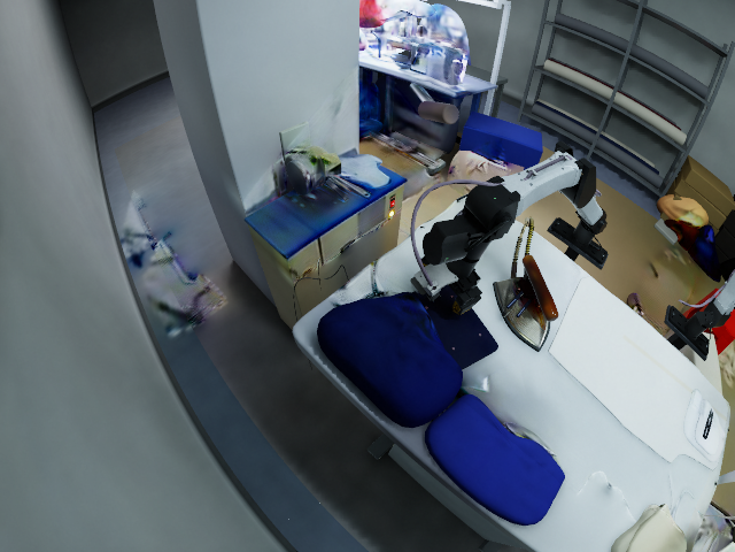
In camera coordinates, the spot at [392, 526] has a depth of 959 mm.
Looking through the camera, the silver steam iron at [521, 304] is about 655 mm away.
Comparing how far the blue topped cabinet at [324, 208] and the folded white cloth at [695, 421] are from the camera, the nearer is the folded white cloth.
